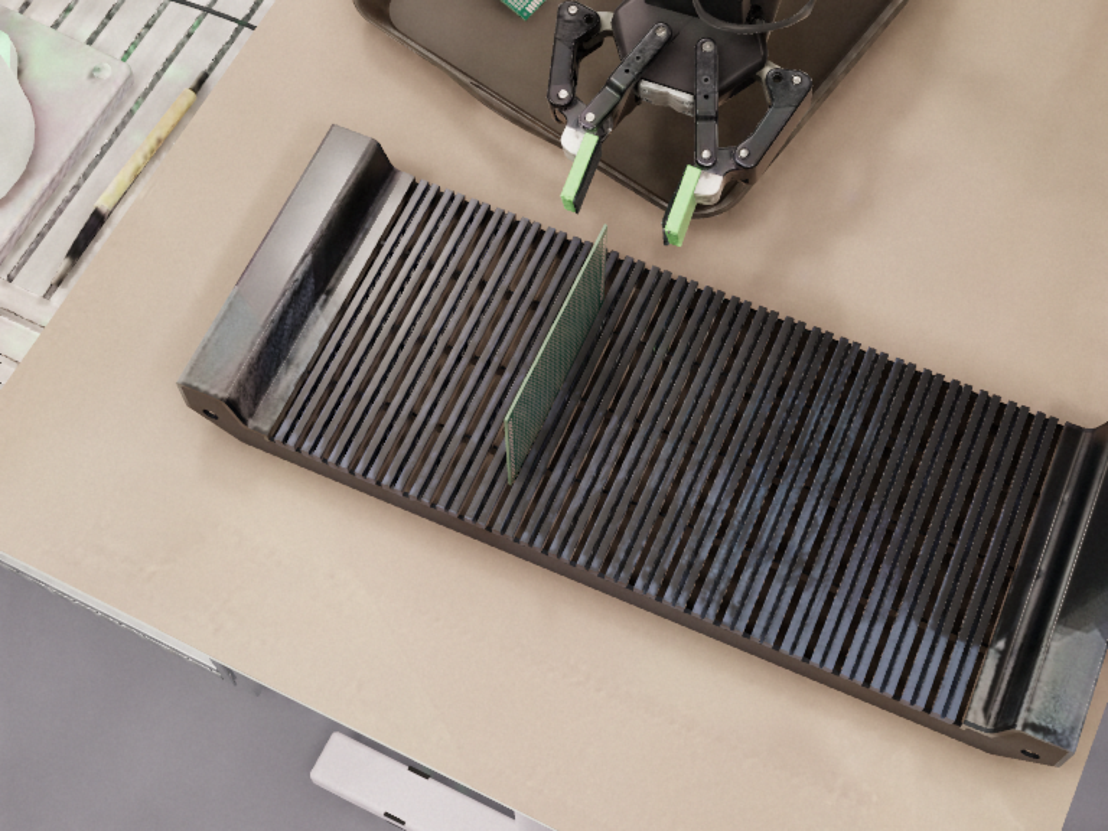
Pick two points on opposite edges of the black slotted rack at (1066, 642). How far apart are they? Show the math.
True size ≈ 18.1 cm
Opposite edges: (613, 597), (738, 297)
Size in the image = √((738 - 613)² + (597 - 297)²) = 325 px
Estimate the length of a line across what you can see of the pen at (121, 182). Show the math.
True size ≈ 18.6 cm
Opposite edges: (51, 278), (204, 70)
Size in the image = √((204 - 51)² + (278 - 70)²) = 258 px
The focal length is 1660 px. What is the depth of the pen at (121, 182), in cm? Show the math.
Distance from the camera = focal length · true size / size in the image = 1660 · 18.6 / 258 = 119.7 cm
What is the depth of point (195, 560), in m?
0.875
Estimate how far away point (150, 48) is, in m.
1.188
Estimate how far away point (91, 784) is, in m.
1.712
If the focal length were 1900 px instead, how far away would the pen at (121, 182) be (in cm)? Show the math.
Distance from the camera = focal length · true size / size in the image = 1900 · 18.6 / 258 = 137.0 cm
